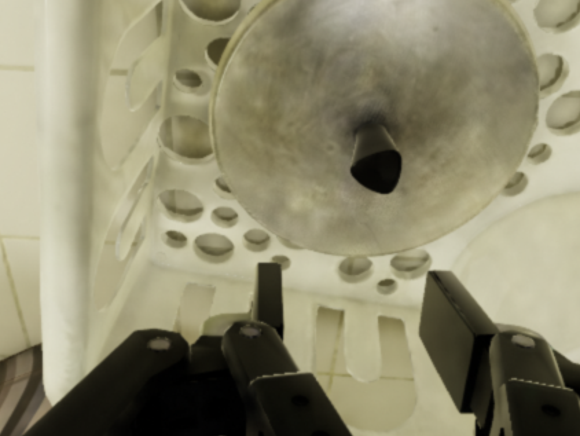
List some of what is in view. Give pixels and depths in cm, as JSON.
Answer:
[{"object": "silver pot lid", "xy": [411, 132], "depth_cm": 28.2}]

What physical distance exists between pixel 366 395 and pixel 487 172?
0.218m

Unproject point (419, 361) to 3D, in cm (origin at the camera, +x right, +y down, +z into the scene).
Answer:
(7.5, 8.3, 34.7)

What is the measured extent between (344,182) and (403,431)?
13.3 centimetres

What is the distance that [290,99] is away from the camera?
273mm

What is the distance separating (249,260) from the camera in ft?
1.168

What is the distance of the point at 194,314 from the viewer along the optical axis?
0.399 metres

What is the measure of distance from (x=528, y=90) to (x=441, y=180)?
0.055 meters

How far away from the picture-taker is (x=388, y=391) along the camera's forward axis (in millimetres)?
443

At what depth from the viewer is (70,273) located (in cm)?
23.0

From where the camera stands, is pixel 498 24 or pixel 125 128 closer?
pixel 498 24

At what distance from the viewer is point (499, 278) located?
321 millimetres

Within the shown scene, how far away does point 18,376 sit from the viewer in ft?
1.281

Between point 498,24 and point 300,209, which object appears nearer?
point 498,24

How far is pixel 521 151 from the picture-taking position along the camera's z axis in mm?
294

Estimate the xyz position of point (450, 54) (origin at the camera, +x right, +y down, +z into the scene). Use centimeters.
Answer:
(6.8, -7.0, 26.3)

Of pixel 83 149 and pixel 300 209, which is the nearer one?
pixel 83 149

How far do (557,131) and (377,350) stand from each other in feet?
0.497
